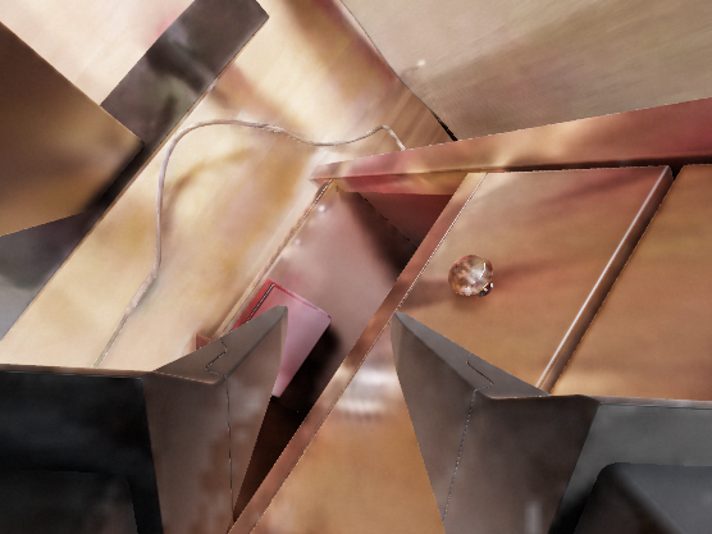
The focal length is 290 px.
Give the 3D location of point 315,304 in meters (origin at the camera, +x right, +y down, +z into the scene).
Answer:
(-0.085, 0.068, 0.540)

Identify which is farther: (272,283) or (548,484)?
(272,283)

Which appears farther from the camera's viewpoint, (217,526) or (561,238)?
(561,238)

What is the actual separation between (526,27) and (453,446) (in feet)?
1.713

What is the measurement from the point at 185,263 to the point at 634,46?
0.709 m

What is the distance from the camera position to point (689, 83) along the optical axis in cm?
37.0

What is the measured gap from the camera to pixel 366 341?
0.760 ft

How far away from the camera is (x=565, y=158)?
192mm

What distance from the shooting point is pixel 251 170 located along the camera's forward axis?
522mm

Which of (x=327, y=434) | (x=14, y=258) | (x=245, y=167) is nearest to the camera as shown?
(x=327, y=434)

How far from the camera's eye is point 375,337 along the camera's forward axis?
227 mm

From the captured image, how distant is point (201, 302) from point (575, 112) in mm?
718

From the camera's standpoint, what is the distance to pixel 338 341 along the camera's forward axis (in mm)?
588

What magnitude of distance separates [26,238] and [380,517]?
0.463 m

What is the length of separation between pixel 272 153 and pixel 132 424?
1.878ft

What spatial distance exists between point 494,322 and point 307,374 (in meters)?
0.474

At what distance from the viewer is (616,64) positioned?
0.384 meters

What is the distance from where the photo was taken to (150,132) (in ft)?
1.110

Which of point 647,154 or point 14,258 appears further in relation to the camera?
point 14,258

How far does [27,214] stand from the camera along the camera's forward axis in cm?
18.2

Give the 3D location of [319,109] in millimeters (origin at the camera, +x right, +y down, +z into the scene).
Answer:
(-82, -319, 558)

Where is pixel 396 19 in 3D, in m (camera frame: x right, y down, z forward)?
(0.060, -0.416, 0.468)

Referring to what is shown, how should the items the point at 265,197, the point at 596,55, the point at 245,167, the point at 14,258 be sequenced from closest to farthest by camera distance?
the point at 14,258
the point at 596,55
the point at 245,167
the point at 265,197
